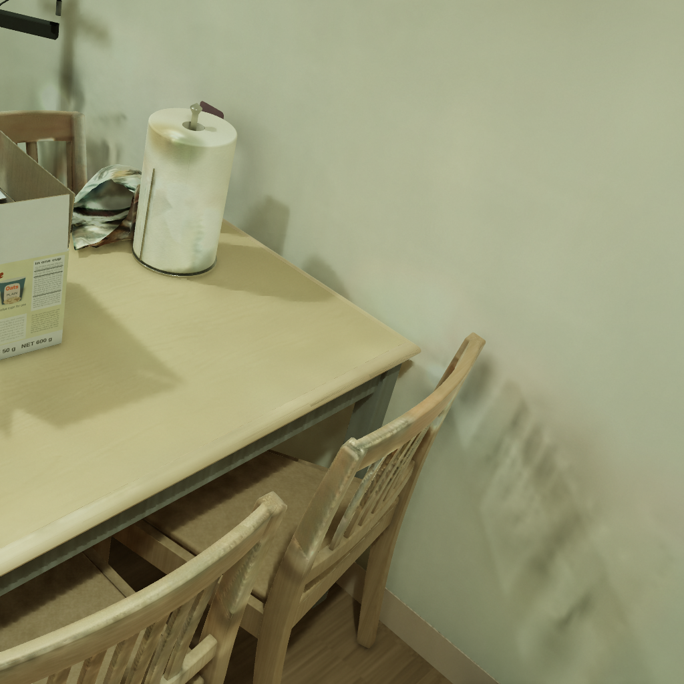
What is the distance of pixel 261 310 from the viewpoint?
186.2cm

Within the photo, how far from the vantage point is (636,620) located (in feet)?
5.910

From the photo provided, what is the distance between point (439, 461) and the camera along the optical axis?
2.012 m

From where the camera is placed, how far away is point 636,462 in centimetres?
170.0

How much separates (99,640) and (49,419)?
1.583 ft

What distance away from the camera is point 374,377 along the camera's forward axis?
1.869 meters

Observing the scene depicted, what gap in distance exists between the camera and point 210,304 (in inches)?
72.35

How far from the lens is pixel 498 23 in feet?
5.325

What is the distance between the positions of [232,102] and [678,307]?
1.064 m

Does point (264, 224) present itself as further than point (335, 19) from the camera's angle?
Yes

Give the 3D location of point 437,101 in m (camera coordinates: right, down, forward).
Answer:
(0.176, -0.440, 1.749)

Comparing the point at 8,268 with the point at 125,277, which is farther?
the point at 125,277

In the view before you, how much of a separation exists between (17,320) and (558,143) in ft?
3.089

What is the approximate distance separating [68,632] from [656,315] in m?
1.053

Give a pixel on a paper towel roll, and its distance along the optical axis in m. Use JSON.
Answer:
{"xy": [188, 185], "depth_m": 1.773}

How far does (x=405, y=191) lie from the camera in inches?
73.16

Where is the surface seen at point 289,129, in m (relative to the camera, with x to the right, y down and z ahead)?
(-0.110, -0.448, 2.010)

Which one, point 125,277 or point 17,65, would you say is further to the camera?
point 17,65
